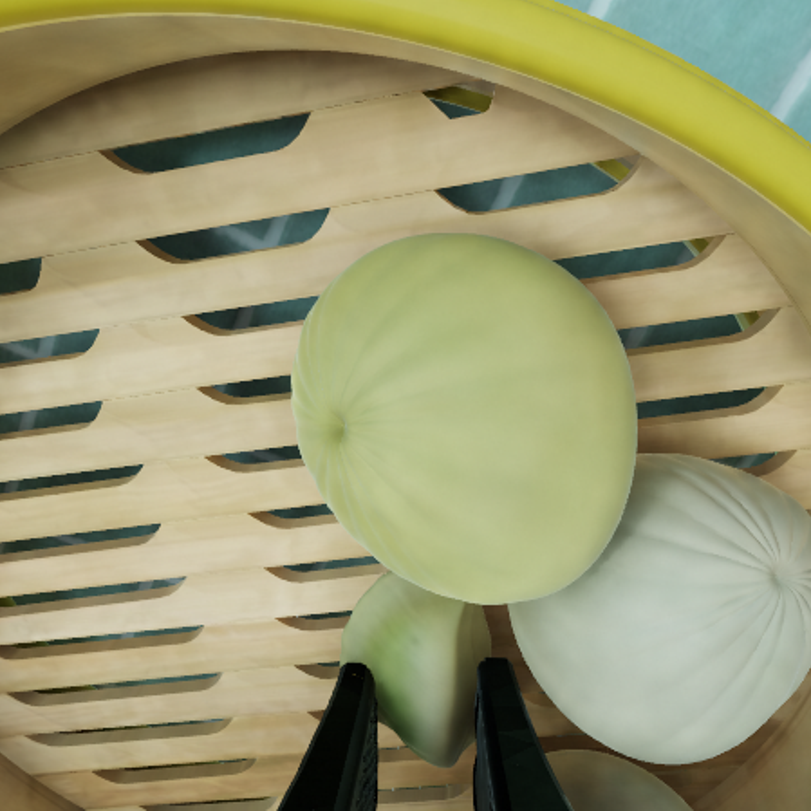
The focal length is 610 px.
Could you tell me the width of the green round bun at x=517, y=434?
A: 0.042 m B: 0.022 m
A

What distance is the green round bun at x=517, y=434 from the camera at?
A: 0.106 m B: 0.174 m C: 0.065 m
C

